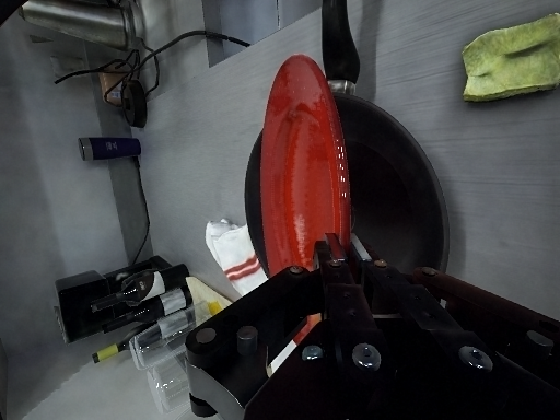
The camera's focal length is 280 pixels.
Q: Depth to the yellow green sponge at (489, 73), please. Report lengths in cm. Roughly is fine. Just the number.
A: 23
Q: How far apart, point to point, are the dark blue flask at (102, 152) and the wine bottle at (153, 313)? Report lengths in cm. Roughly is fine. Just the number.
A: 56
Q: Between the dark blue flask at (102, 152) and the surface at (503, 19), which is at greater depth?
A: dark blue flask at (102, 152)
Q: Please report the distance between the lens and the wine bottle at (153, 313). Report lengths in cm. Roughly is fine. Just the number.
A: 84
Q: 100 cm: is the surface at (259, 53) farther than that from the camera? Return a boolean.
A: False
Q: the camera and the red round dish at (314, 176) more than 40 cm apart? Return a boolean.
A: False
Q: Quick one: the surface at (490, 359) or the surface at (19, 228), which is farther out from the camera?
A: surface at (19, 228)
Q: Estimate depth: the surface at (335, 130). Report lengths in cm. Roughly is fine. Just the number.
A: 15
